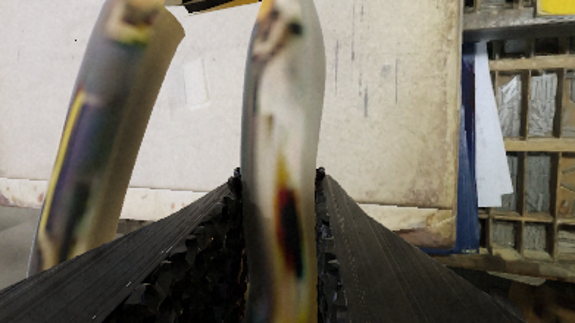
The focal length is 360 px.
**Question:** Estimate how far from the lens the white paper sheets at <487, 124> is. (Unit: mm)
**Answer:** 425 millimeters

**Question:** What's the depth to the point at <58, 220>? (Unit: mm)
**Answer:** 88 millimeters

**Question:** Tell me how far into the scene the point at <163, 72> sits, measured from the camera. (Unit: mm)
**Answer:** 97 millimeters

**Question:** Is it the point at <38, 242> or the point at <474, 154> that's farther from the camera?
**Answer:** The point at <474, 154>

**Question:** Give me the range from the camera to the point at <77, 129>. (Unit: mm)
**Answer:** 88 millimeters

